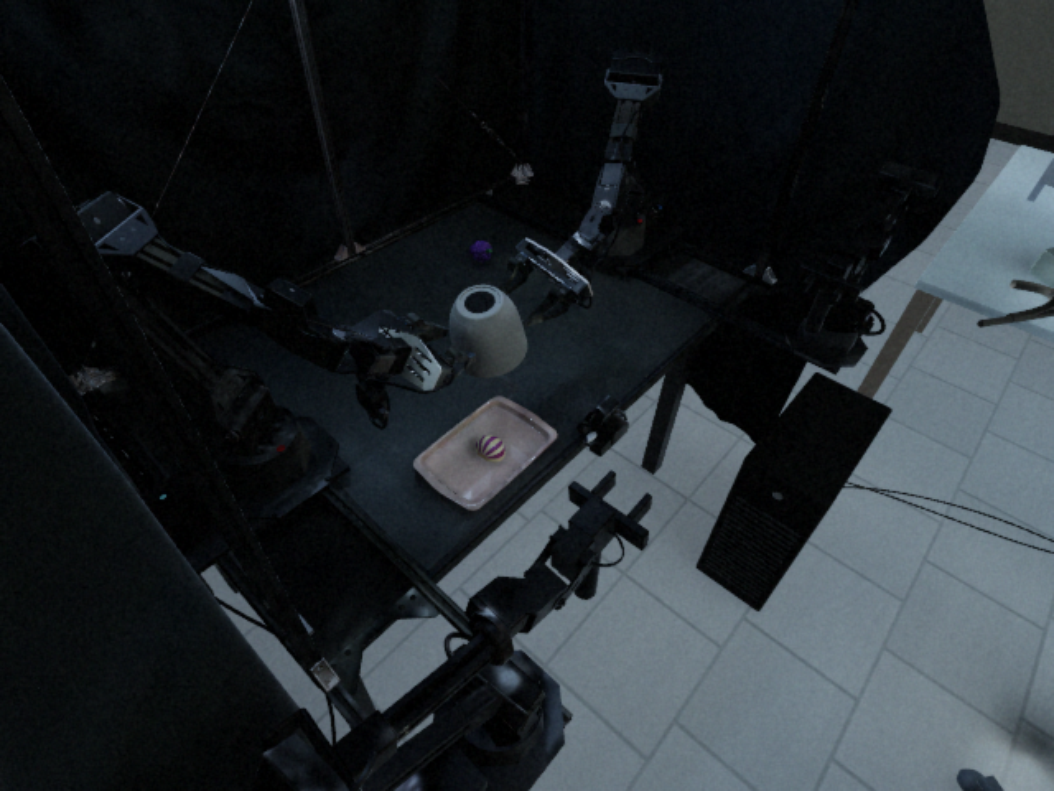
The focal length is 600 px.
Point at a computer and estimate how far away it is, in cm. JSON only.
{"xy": [796, 485], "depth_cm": 131.2}
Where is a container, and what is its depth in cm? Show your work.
Location: (483, 317)
Edge pixels: (471, 286), (500, 375)
Span in the image = sqrt((500 - 471)**2 + (375 - 286)**2) = 94 px
Actual span ~ 14.7 cm
Depth = focal length * actual span / span in the image = 600 * 14.7 / 94 = 93.8 cm
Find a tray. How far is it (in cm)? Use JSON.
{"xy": [450, 480], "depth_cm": 98.1}
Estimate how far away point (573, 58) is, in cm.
143.7
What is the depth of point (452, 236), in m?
1.514
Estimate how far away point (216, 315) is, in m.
1.239
